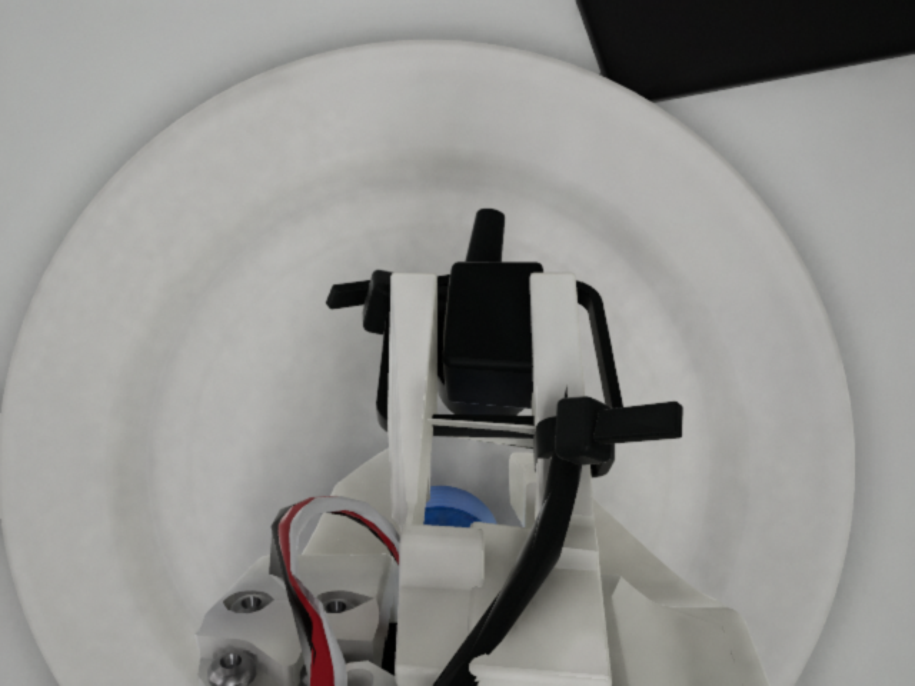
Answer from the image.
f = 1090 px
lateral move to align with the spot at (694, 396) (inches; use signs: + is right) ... 2.1
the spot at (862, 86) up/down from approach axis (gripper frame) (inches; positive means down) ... -2.3
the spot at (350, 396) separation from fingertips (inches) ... 1.3
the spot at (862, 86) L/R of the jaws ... right
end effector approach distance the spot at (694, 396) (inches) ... 1.1
